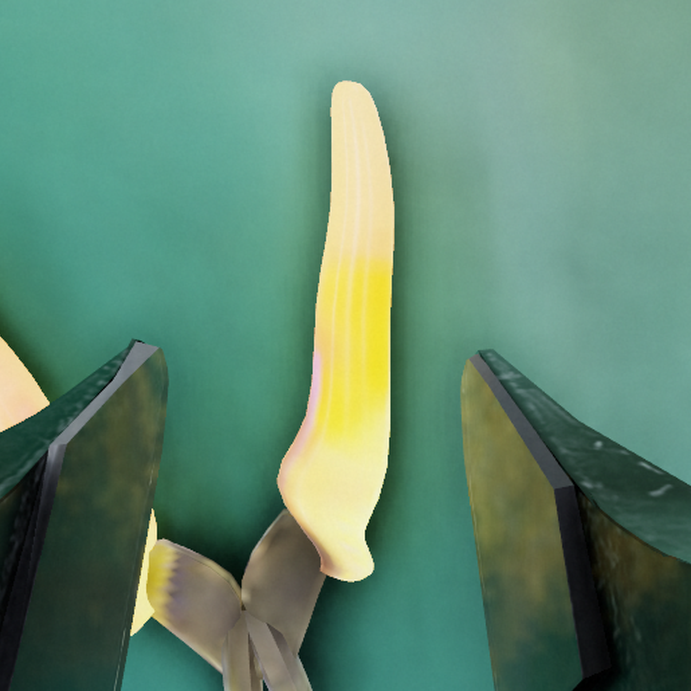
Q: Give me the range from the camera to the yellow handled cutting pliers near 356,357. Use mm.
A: 159 millimeters from the camera.
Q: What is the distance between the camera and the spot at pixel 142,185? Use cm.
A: It's 17.4 centimeters away.
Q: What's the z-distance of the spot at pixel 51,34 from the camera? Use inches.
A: Roughly 6.8 inches from the viewpoint.
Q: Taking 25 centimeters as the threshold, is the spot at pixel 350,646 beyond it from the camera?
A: No.
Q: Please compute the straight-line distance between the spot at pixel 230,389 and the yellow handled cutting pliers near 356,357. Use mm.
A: Straight line: 33 millimeters.
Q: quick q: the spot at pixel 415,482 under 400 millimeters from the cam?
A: Yes.
